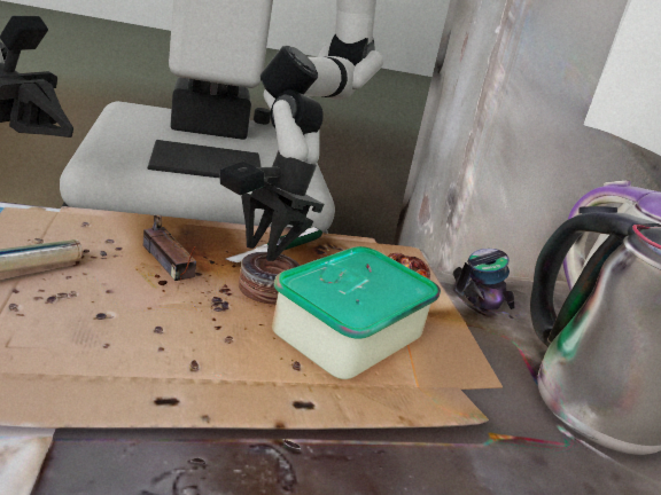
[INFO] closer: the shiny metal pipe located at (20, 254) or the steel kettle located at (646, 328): The steel kettle
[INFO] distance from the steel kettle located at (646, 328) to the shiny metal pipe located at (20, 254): 734 millimeters
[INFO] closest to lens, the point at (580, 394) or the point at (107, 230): The point at (580, 394)
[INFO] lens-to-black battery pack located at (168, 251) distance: 818 millimeters
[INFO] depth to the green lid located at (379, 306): 711 millimeters
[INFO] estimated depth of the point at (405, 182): 1803 millimeters
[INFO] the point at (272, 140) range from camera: 1288 millimeters
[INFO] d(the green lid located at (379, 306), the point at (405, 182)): 1137 millimeters
